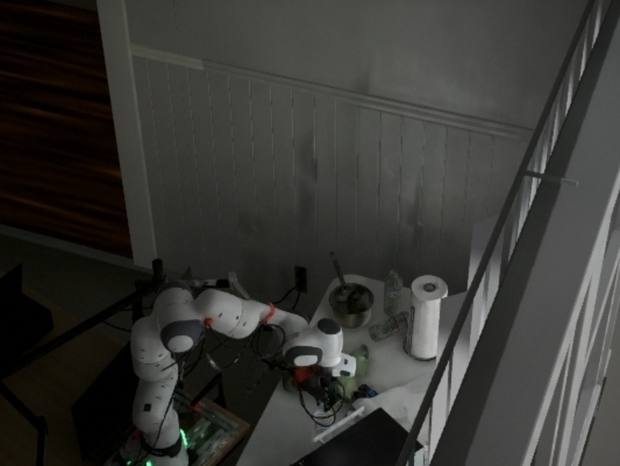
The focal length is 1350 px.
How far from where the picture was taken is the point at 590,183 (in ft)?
9.117

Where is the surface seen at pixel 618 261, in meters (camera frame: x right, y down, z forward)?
(0.886, 0.082, 3.873)

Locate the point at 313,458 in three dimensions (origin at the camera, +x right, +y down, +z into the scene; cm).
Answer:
(1.0, 66.4, 397.3)

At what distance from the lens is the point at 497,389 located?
2.377 m

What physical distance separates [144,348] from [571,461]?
1366mm

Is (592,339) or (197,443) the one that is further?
(197,443)

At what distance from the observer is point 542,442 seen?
3.081 m

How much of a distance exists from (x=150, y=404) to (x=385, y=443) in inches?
28.07

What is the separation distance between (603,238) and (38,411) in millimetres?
2243

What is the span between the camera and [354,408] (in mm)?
4371

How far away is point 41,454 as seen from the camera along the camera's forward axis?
3.551 meters

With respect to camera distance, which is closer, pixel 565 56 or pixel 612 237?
pixel 565 56

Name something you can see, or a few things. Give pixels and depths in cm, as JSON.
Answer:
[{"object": "water bottle", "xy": [392, 294], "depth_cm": 458.3}]

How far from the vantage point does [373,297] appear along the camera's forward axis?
15.548 ft

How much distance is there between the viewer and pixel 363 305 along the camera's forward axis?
4677 millimetres

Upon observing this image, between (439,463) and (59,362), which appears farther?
(59,362)

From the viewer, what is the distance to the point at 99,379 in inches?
170.10

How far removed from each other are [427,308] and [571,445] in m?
0.624
